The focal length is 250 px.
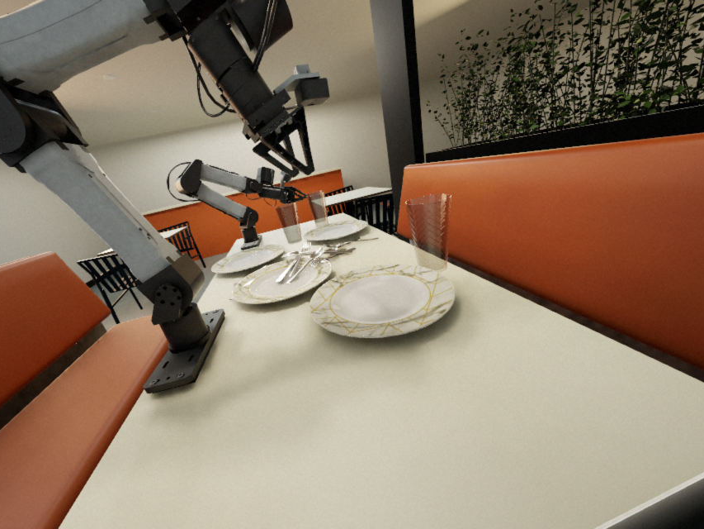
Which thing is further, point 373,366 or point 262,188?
point 262,188

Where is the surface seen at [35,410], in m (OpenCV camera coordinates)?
(-1.107, 0.505, 0.749)

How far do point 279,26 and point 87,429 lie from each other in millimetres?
1102

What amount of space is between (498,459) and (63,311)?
1.621m

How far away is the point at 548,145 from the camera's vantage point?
93.5cm

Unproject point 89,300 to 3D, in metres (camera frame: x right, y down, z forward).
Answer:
(-1.356, 0.183, 1.140)

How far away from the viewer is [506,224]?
0.902 meters

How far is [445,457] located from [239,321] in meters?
0.407

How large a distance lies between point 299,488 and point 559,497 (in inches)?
7.61

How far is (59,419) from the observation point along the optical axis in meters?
0.701

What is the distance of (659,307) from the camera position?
58.6cm

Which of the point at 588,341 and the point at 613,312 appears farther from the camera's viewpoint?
the point at 613,312

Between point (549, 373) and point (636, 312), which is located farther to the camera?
point (636, 312)

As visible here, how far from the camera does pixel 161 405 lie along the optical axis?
31.5 cm

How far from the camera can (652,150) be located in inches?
22.98

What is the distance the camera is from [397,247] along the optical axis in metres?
0.737

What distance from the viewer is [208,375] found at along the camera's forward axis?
1.169 feet
